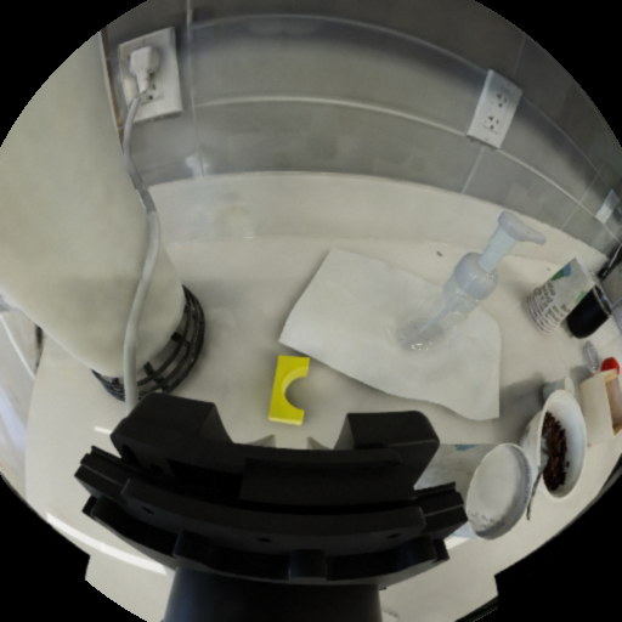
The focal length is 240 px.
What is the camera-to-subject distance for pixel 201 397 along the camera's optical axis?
0.224m

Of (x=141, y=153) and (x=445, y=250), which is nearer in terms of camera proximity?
(x=141, y=153)

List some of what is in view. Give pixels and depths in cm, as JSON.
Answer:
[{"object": "white cable", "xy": [141, 299], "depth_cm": 13.3}, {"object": "black wire stand", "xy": [164, 382], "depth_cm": 20.6}, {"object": "yellow arch block", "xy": [277, 407], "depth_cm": 19.9}, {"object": "clear soap pump bottle", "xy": [428, 328], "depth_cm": 23.2}, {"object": "white bowl", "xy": [561, 405], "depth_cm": 19.1}, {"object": "white paper", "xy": [351, 332], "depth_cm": 26.7}]

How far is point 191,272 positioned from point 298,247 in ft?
0.532

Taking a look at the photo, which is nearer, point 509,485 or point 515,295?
point 509,485

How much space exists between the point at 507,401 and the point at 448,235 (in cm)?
30.6

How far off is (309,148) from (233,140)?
0.095 m

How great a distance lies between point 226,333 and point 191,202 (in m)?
0.197

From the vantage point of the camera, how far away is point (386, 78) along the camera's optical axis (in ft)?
0.578

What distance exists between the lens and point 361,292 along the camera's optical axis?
30.2 cm

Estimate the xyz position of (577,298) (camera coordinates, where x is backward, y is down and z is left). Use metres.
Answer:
(-0.226, -0.021, -0.447)

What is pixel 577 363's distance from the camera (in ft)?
0.905

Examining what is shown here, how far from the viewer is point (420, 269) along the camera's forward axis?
35.4 centimetres

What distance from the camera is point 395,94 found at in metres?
0.193

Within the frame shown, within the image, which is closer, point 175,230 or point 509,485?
point 509,485

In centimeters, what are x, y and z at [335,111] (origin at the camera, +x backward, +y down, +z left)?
(-21.6, -23.5, -2.9)

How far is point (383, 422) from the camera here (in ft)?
0.153

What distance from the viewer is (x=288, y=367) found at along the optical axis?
22.0 cm
